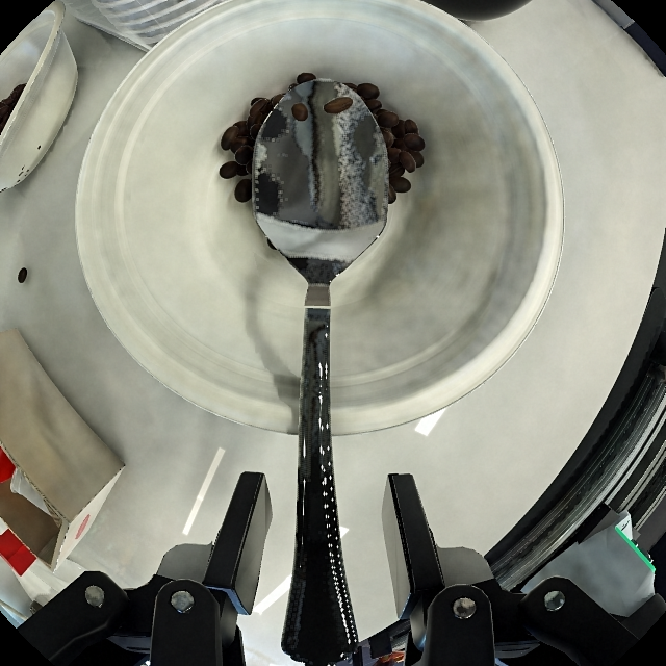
Is pixel (x=279, y=480) leftwards compared to the claw? Yes or no?
Yes.
The silver spoon located at (x=309, y=202) closer than 6 inches to the fingertips? Yes or no?
Yes.
remaining gripper advance to pixel (x=579, y=168)? Give it in inches. Round it. Reply in plain English.
Along the tool axis, pixel (x=579, y=168) sits beyond the tool tip by 3 inches.
How far apart sideways are the gripper tips and pixel (x=566, y=478), and in what direction? Give it in inches. Round it. Reply in plain English.
To be in line with pixel (x=566, y=478), the fingertips should slide 9 inches right.
Tool tip moves 2.9 inches along its heading. Still short of pixel (x=279, y=480) afterwards? Yes or no?
No.
if the hand moves 8 inches straight ahead, does it still fall short of pixel (x=566, y=478)
Yes or no?
No.
Operator question: is pixel (x=579, y=168) on the right of the gripper? Yes or no?
Yes.
